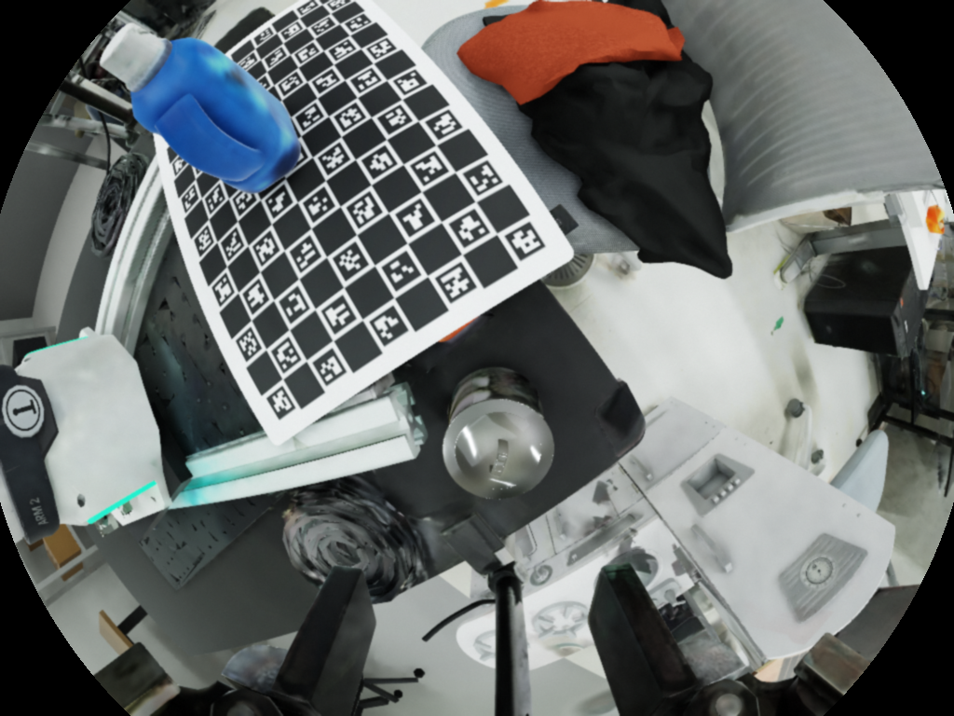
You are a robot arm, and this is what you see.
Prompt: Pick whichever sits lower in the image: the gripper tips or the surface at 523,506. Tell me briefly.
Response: In the image, the gripper tips appear lower than the surface at 523,506.

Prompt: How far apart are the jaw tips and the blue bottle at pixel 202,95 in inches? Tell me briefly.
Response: 7.8 in, roughly.

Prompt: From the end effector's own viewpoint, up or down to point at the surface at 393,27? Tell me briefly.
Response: The gripper should go up.

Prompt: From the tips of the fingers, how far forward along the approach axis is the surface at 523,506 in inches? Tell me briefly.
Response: 6.5 in.

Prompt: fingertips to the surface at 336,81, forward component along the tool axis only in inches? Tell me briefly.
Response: It's 4.4 in.

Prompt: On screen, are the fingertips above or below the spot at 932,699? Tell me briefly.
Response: The fingertips appear above the spot at 932,699 in the photo.

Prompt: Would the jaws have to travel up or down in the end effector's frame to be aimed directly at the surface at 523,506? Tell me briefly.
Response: It's down in the gripper's frame.

